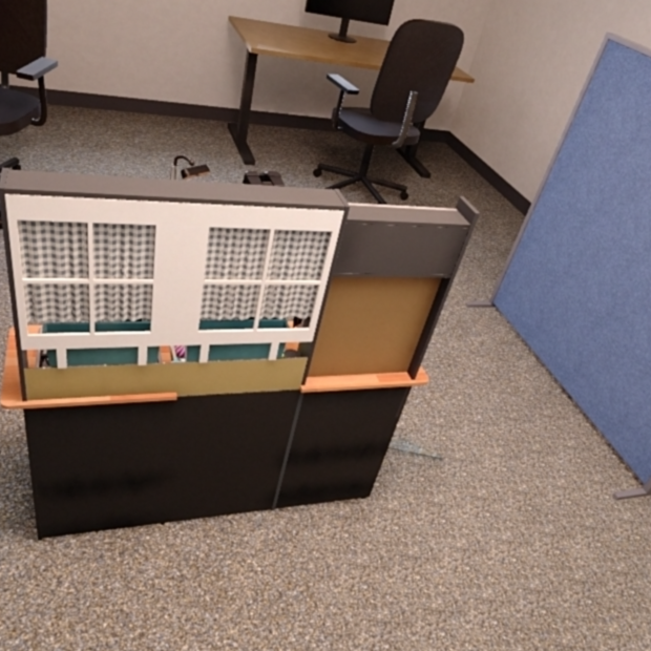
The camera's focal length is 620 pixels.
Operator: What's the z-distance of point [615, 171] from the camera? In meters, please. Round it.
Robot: 2.4 meters.
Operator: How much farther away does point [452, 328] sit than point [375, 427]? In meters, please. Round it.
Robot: 1.1 meters.
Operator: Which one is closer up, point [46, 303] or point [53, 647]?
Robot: Point [46, 303].
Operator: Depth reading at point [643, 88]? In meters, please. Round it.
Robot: 2.3 meters.
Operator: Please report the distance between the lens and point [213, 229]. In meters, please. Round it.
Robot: 1.3 meters.
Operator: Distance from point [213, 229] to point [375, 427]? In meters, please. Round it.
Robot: 0.8 meters.
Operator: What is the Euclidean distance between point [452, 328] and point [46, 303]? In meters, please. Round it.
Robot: 2.1 meters.
